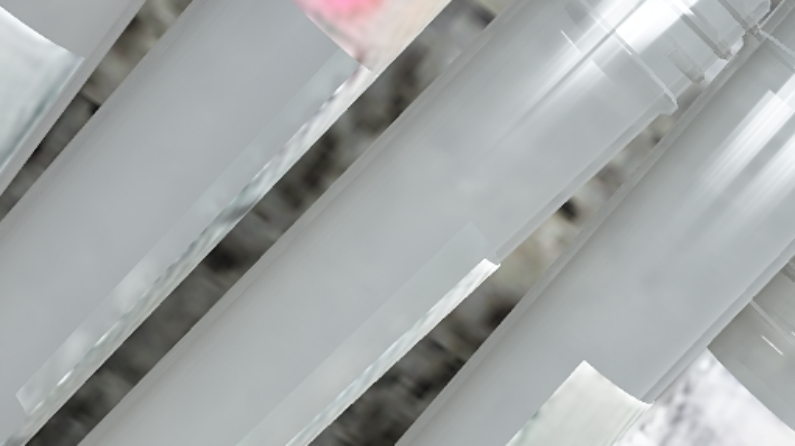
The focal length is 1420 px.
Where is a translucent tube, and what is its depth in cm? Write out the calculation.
Location: (150, 180)
Edges: (35, 181), (161, 302)
Apparent span = √((161 − 35)² + (302 − 181)²) = 175 px
True span ≈ 1.5 cm
Depth = focal length × true span ÷ apparent span = 1420 × 1.5 ÷ 175 = 12.2 cm
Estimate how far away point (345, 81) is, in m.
0.120
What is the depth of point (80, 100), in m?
0.134
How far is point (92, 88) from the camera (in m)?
0.133
